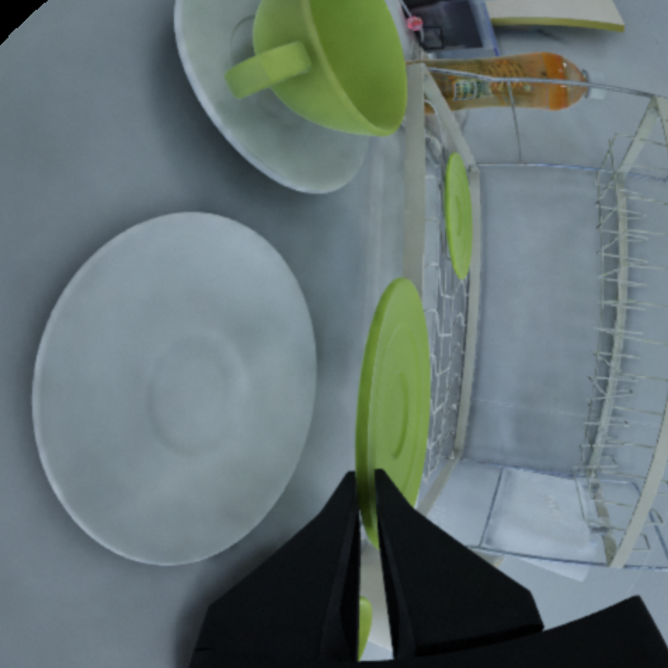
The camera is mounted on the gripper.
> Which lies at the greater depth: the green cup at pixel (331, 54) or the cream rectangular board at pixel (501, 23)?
Measured from the camera, the farther of the green cup at pixel (331, 54) and the cream rectangular board at pixel (501, 23) is the cream rectangular board.
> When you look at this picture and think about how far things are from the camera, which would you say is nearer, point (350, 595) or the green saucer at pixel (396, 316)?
From the camera's viewpoint, the closer of point (350, 595) and the green saucer at pixel (396, 316) is point (350, 595).
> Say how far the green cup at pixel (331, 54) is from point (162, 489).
The distance of the green cup at pixel (331, 54) from point (162, 489) is about 24.3 centimeters.
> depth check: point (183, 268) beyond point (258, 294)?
no
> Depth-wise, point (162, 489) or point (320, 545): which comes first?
Point (162, 489) and point (320, 545) differ in depth, and the closer of them is point (320, 545).
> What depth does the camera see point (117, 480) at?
Along the camera's viewing axis, point (117, 480) is 9.0 centimeters out.
